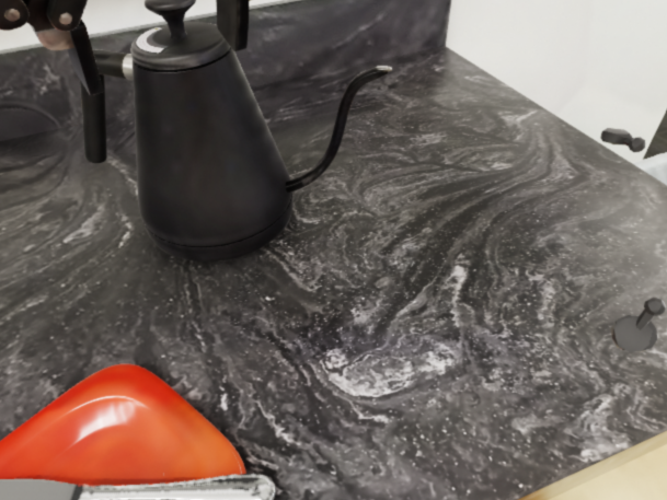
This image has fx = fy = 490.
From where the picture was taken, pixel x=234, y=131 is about 38.8 centimetres away.
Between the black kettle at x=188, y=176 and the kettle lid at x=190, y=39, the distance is 10.0 centimetres.
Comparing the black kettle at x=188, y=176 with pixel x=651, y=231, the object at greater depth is pixel x=651, y=231.
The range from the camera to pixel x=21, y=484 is 27.6 centimetres.
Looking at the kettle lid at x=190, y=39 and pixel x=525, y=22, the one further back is pixel x=525, y=22.
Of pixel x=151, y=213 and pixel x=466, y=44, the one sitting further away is pixel x=466, y=44.
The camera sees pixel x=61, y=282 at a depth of 42.3 centimetres.
